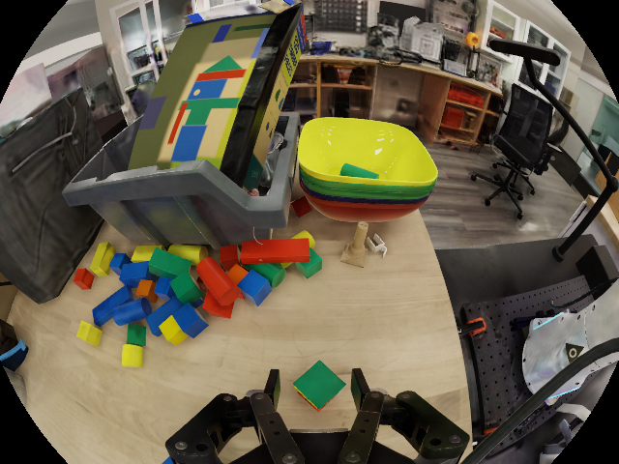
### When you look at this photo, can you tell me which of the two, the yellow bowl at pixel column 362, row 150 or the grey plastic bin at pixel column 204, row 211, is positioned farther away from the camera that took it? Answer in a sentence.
Of the yellow bowl at pixel column 362, row 150 and the grey plastic bin at pixel column 204, row 211, the one sitting further away is the yellow bowl.

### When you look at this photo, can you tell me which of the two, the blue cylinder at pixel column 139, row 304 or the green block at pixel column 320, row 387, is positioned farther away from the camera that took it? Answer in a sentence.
Of the blue cylinder at pixel column 139, row 304 and the green block at pixel column 320, row 387, the one sitting further away is the blue cylinder.

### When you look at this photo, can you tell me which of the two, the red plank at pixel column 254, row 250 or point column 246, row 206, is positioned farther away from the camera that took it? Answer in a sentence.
Of the red plank at pixel column 254, row 250 and point column 246, row 206, the one sitting further away is the red plank at pixel column 254, row 250.

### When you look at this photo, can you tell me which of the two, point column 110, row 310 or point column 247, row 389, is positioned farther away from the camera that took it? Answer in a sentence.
Of point column 110, row 310 and point column 247, row 389, the one sitting further away is point column 110, row 310.

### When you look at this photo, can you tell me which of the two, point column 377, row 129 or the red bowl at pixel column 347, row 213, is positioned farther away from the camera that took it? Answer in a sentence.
Of point column 377, row 129 and the red bowl at pixel column 347, row 213, the one sitting further away is point column 377, row 129.

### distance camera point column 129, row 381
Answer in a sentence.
The range from the camera to point column 129, row 381 is 197 mm.

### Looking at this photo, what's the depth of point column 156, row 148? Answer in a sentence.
The estimated depth of point column 156, row 148 from the camera is 267 mm.

